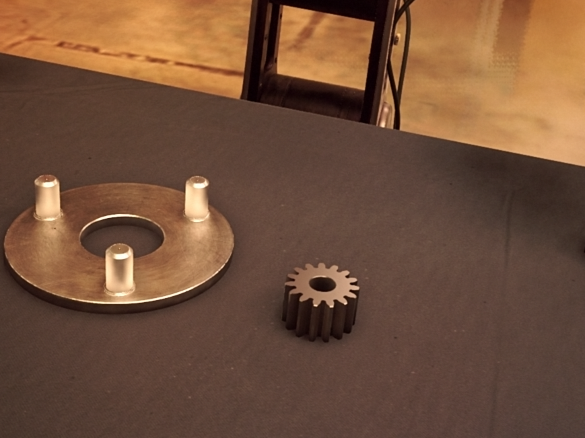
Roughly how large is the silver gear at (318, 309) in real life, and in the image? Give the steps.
True size ≈ 4.4 cm
Edges: (314, 340), (325, 267)
Apparent size = √((325 - 314)² + (340 - 267)²) = 74 px
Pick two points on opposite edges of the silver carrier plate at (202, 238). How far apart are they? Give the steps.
True size ≈ 13.6 cm
Edges: (4, 243), (233, 245)
Apparent size = √((233 - 4)² + (245 - 243)²) = 229 px
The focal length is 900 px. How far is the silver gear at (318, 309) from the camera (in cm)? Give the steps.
Distance = focal length · true size / apparent size = 900 · 4.4 / 74 = 53.5 cm
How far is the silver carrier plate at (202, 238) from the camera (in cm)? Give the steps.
Distance = focal length · true size / apparent size = 900 · 13.6 / 229 = 53.4 cm
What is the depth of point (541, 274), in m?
0.587
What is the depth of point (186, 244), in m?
0.556
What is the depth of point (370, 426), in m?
0.446
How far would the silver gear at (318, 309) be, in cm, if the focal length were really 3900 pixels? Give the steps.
Distance = focal length · true size / apparent size = 3900 · 4.4 / 74 = 231.9 cm
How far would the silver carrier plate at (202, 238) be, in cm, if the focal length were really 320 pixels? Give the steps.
Distance = focal length · true size / apparent size = 320 · 13.6 / 229 = 19.0 cm
